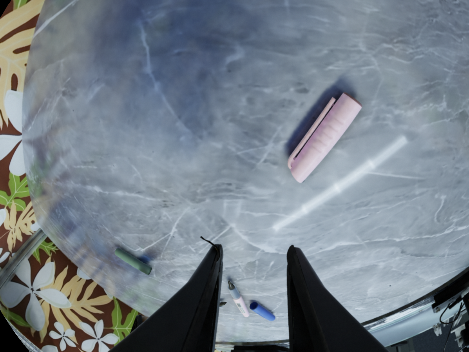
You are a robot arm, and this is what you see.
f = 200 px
Give me the side offset to the green pen cap near x=141, y=267, measured from the fingertips.
Answer: Left: 160 mm
How far does the blue pen cap near x=271, y=316 lie from the point of view of this shot?
Answer: 244 mm
vertical distance from gripper axis to the green pen cap near x=141, y=267 (gripper frame)?
Answer: Down: 143 mm
Is point x=396, y=217 within a radius of 54 mm around the gripper fingertips? Yes or no?
Answer: No
left or right to line up w/ the blue pen cap near x=271, y=316?
Answer: Right
